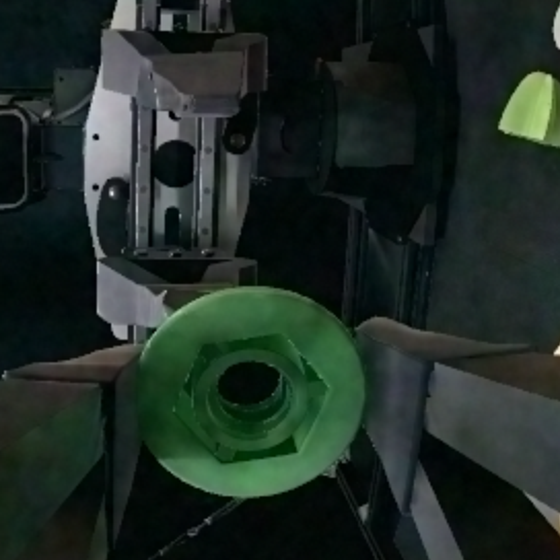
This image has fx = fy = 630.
how far away is the surface at column 427, row 211 from the camera in this shot
Options: 41 inches | 20 inches
Answer: 20 inches
Okay, the surface at column 303, row 433 versus the light green toy vegetable @ column 540, row 95: which one's closer to the camera?
Options: the light green toy vegetable @ column 540, row 95 | the surface at column 303, row 433
Answer: the surface at column 303, row 433
Tell me how far into the scene the surface at column 408, row 239 sits, measured from the camera.
Options: 13 inches | 22 inches | 4 inches | 8 inches
Answer: 22 inches
From the camera, how far is the surface at column 27, row 11?
Options: 46 inches | 86 inches | 13 inches | 25 inches
Answer: 25 inches
